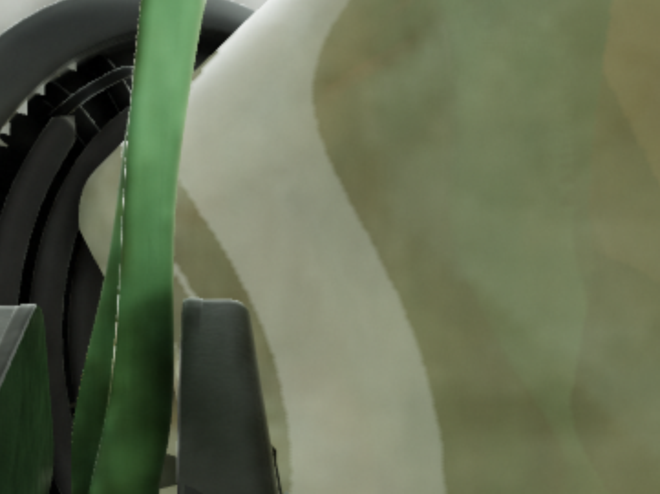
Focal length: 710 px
Depth-wise, point x=322, y=15 or point x=33, y=213: which comes first?
[A] point x=322, y=15 [B] point x=33, y=213
[A]

Depth-wise, point x=275, y=178 or point x=46, y=482: which comes first?
[A] point x=275, y=178 [B] point x=46, y=482
[B]

How far is point x=322, y=15 located from point x=328, y=354?
[A] 5.4 cm [B] 3.3 cm
[A]

Along the viewing direction, how far away is point x=256, y=167?
[A] 12.6 cm [B] 6.2 cm [C] 3.1 cm [D] 1.5 cm
[A]

Depth of point x=300, y=200 from the viewer?
[A] 19.1 cm [B] 11.9 cm [C] 7.5 cm
[B]

Find the distance between point x=275, y=178 and point x=256, y=167. Use centimetres.
0.5 cm

